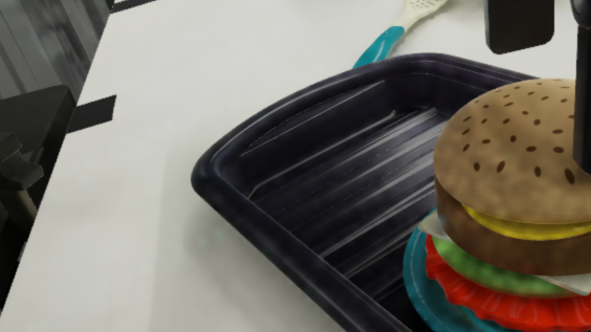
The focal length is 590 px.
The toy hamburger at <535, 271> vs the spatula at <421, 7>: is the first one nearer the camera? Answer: Yes
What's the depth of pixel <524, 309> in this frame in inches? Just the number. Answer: 6.5
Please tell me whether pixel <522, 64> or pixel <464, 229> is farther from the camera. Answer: pixel <522, 64>
